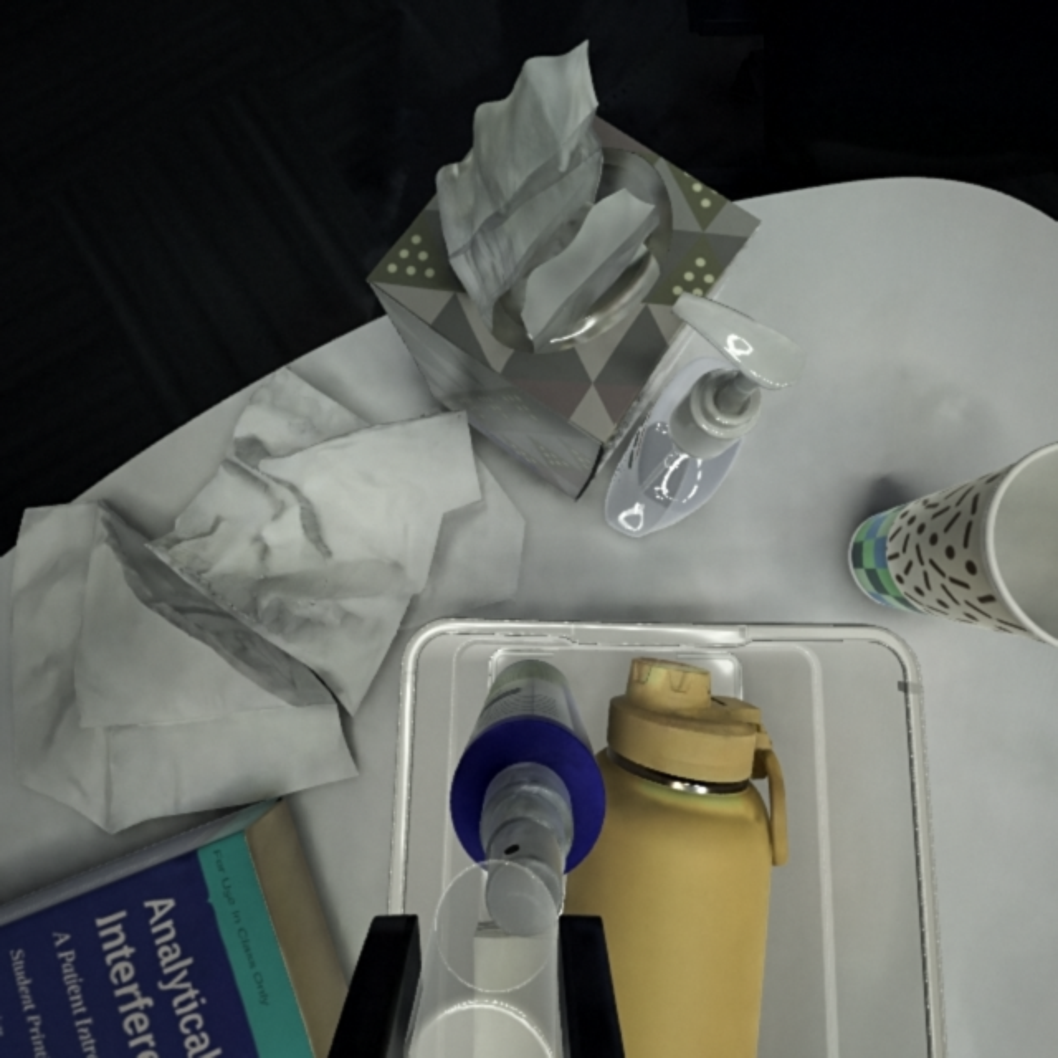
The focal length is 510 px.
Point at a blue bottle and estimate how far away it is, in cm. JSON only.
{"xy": [546, 705], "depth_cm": 19.3}
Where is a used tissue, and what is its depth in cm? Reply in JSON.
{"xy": [343, 528], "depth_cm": 30.0}
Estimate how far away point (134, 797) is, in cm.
29.0
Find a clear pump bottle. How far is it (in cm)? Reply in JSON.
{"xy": [671, 480], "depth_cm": 21.2}
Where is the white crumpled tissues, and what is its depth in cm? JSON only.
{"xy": [219, 703], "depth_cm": 27.0}
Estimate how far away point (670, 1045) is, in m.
0.200
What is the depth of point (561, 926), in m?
0.078
